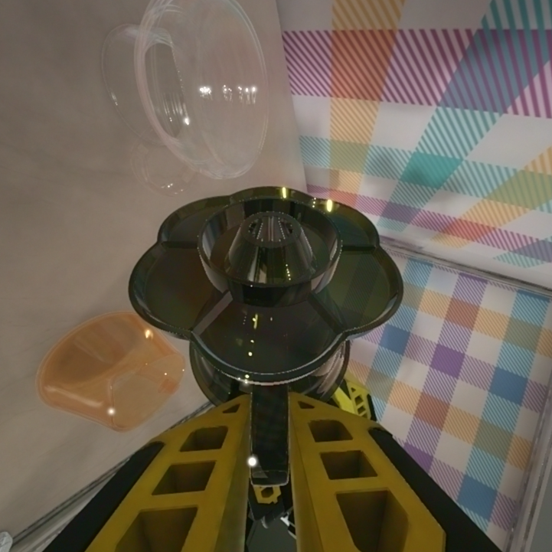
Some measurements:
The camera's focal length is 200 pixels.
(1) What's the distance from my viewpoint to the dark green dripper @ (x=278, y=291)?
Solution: 58 mm.
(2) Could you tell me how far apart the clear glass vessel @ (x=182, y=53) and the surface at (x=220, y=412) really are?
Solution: 176 mm.
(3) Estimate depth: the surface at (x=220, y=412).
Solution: 66 mm.
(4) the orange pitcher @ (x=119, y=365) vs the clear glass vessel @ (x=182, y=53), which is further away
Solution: The orange pitcher.
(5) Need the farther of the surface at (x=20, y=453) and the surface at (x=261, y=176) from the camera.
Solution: The surface at (x=261, y=176).
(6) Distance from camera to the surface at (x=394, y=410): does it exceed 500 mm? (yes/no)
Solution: Yes.
